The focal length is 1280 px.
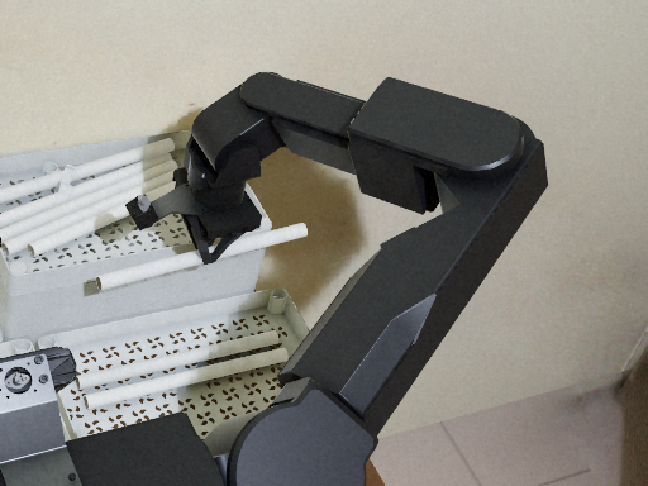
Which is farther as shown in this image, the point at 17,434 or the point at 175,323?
the point at 175,323

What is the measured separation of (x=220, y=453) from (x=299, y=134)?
38.8 cm

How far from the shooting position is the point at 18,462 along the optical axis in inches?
37.92

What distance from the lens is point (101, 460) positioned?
98.4 cm

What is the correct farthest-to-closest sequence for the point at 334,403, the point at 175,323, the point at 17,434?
the point at 175,323, the point at 334,403, the point at 17,434

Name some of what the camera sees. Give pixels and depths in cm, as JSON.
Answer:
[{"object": "white rod", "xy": [114, 281], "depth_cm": 142.4}]

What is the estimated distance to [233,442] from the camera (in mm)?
1028

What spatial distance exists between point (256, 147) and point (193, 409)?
0.37 m

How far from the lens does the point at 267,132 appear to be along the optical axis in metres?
1.34

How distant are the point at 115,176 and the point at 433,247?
604mm

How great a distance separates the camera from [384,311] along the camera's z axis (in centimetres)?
111.3

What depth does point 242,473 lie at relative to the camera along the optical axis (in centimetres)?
100.8

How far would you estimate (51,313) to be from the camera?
1517mm

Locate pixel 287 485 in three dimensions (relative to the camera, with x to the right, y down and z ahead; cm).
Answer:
(-2.9, 19.3, 102.2)

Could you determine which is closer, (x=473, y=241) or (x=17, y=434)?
(x=17, y=434)

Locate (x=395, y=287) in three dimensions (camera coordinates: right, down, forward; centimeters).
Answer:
(6.3, 4.0, 112.6)

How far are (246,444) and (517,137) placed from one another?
1.274ft

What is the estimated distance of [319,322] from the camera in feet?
3.74
